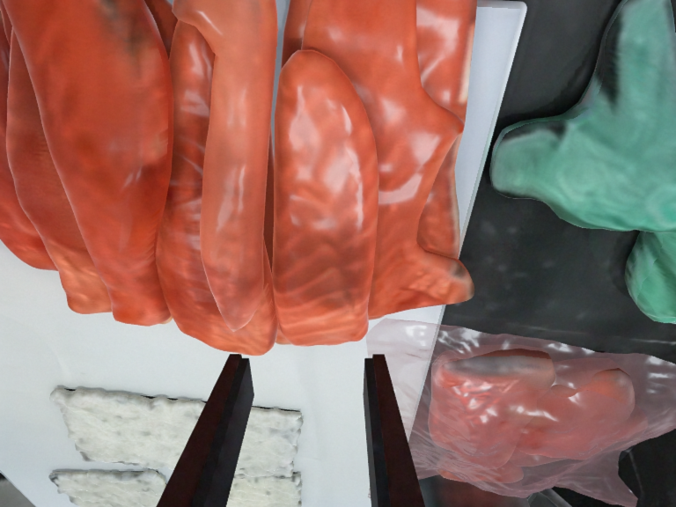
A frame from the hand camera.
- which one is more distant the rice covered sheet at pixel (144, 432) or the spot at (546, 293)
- the rice covered sheet at pixel (144, 432)
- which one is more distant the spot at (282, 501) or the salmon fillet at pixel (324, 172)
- the spot at (282, 501)
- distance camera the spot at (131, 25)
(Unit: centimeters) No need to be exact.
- approx. 12 cm
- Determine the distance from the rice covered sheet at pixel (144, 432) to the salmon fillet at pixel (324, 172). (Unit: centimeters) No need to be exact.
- approx. 29 cm
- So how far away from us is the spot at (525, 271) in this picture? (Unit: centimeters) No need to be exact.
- approx. 23 cm
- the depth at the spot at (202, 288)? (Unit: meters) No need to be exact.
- approx. 0.17 m
